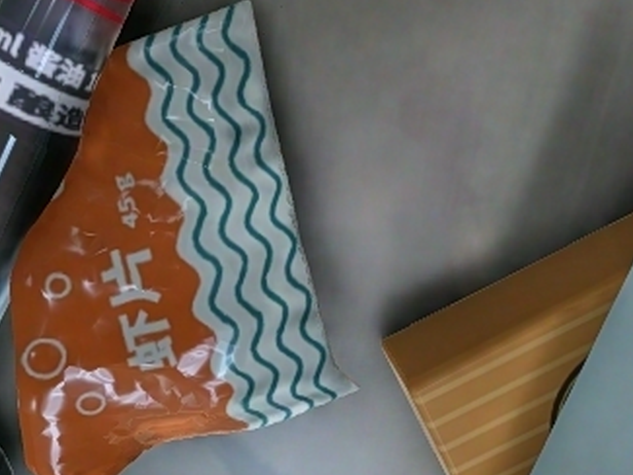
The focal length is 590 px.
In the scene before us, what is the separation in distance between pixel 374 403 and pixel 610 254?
0.09 m

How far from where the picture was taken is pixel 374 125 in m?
0.18

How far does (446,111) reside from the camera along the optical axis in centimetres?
17.9

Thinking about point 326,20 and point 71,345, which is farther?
point 326,20

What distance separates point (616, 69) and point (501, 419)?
11.0 cm

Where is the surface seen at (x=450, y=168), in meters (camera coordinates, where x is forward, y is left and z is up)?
(0.184, -0.041, 0.021)

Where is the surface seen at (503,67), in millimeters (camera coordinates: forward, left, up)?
(178, -55, 50)

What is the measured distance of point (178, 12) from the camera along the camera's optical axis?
16.1 centimetres

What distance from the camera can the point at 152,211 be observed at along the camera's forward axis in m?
0.15

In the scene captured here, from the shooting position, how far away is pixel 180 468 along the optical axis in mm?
199

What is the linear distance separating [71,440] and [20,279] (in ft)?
0.15

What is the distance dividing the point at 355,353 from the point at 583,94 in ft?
0.35

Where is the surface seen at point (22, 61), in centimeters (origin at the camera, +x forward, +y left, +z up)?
(13.1, 6.7, 4.0)

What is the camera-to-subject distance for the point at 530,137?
0.18 metres

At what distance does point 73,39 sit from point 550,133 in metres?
0.14

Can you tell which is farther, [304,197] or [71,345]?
[304,197]

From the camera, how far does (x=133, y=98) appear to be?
0.501ft

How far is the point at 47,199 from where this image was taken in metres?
0.15

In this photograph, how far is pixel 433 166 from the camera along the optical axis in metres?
0.18
